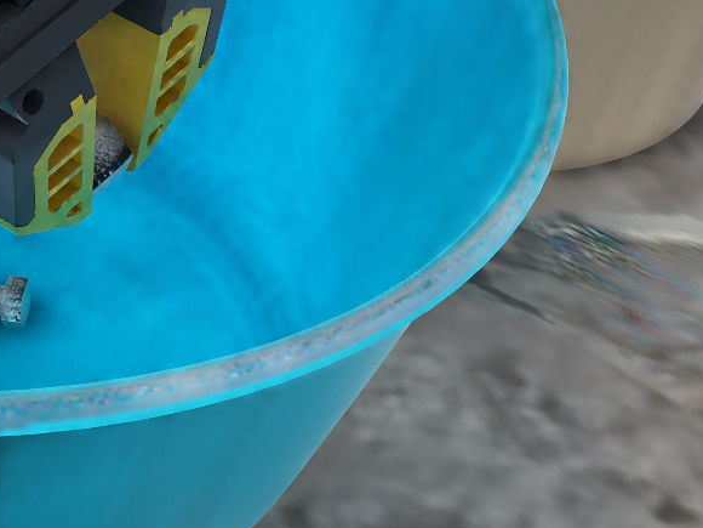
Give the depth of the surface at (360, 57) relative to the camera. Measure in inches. 19.6 inches
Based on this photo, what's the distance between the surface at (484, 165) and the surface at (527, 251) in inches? 6.1 inches
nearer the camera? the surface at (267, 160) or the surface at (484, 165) the surface at (484, 165)
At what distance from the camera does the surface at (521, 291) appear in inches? 21.8 inches
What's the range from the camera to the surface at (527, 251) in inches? 22.4 inches
